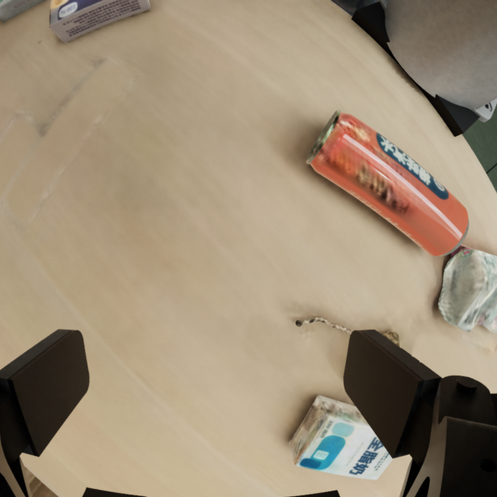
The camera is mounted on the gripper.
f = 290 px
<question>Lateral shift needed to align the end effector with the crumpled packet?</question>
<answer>right: 24.1 cm</answer>
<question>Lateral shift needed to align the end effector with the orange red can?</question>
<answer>right: 12.7 cm</answer>
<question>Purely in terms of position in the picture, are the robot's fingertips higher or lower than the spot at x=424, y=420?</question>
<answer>higher</answer>
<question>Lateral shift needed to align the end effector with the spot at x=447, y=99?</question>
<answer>right: 23.5 cm</answer>
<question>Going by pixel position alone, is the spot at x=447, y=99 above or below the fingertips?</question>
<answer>above</answer>
